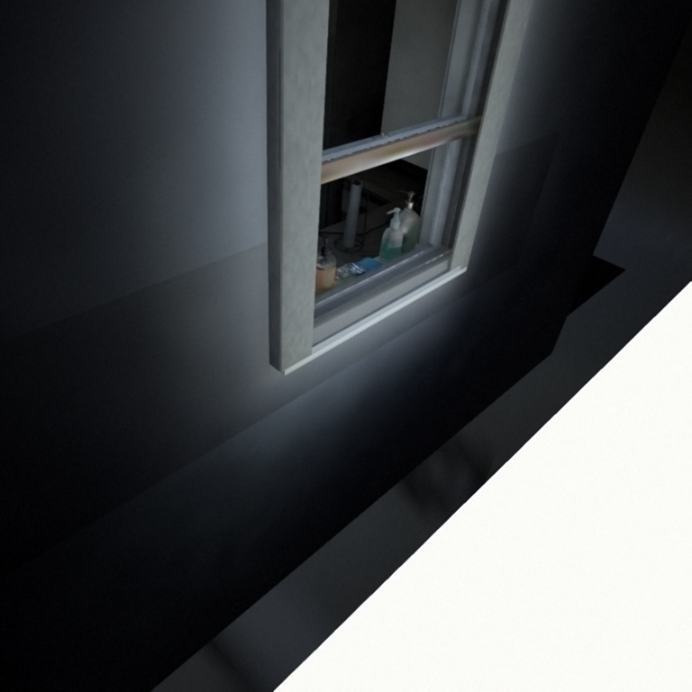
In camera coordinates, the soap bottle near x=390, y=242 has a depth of one hundred seventy-eight centimetres.
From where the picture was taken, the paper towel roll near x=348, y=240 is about two hundred thirty-six centimetres away.
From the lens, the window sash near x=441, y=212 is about one hundred seventy-three centimetres away.
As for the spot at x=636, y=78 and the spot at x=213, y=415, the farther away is the spot at x=636, y=78.
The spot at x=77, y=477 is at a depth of one hundred thirteen centimetres.
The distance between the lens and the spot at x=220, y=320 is one hundred nineteen centimetres.
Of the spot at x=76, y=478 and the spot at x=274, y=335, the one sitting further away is the spot at x=274, y=335.
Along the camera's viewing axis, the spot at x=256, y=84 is ninety-six centimetres out.
